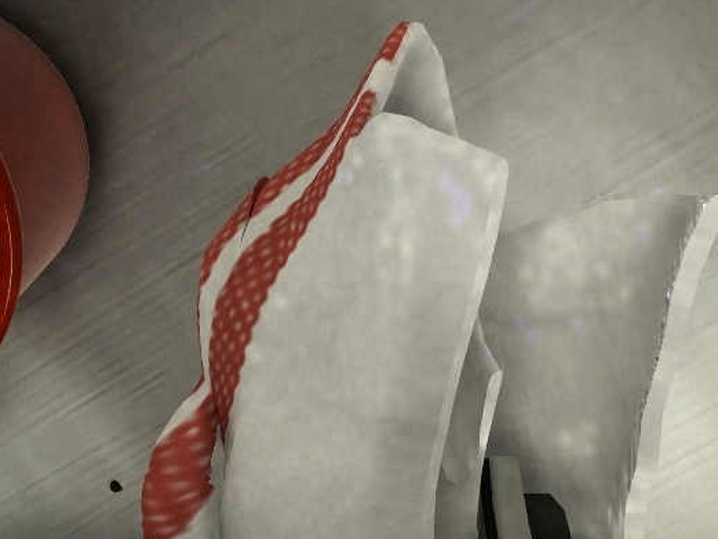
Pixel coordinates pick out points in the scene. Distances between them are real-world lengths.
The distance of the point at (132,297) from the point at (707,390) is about 16.0 centimeters.
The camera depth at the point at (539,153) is 30.2 centimeters.
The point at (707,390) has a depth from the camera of 32.1 centimeters.
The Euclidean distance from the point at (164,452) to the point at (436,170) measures 5.3 centimeters.
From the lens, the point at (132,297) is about 31.6 centimeters away.
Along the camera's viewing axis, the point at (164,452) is 15.4 centimeters out.
